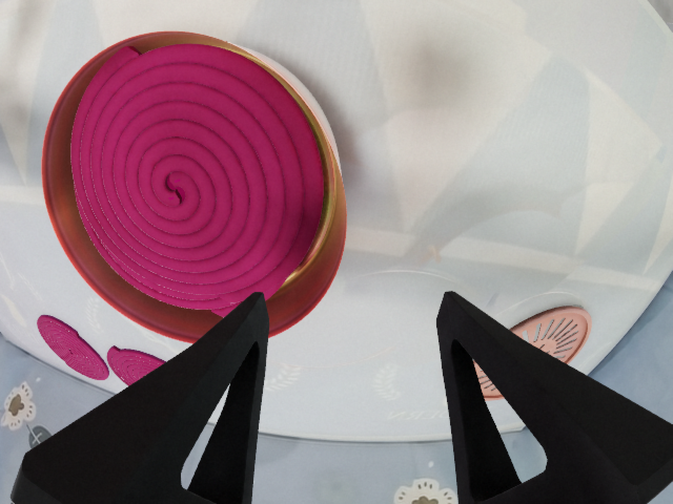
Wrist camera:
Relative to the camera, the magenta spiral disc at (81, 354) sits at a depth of 26.6 cm.
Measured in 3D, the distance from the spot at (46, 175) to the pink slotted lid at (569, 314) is 41.1 cm.
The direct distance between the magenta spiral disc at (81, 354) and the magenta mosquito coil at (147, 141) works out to 34.6 cm.
